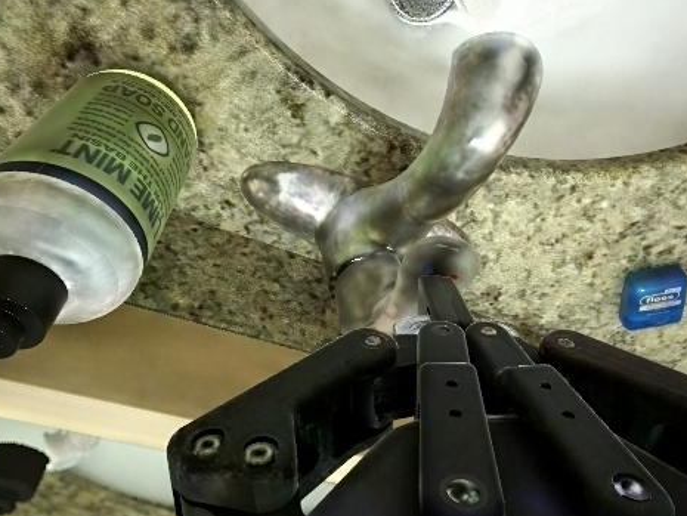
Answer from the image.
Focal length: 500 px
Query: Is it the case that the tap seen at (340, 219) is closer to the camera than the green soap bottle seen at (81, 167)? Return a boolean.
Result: False
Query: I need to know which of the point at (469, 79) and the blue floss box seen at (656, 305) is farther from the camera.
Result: blue floss box seen at (656, 305)
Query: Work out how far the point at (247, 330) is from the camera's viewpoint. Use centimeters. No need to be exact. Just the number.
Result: 28
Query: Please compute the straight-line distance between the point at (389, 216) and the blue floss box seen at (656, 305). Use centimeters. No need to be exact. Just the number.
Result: 23
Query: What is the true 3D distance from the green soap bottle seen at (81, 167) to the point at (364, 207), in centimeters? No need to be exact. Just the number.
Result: 13
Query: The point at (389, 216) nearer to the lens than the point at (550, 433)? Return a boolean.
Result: False
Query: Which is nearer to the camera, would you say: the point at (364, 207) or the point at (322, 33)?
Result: point at (364, 207)
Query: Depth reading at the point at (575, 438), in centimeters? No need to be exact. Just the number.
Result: 8
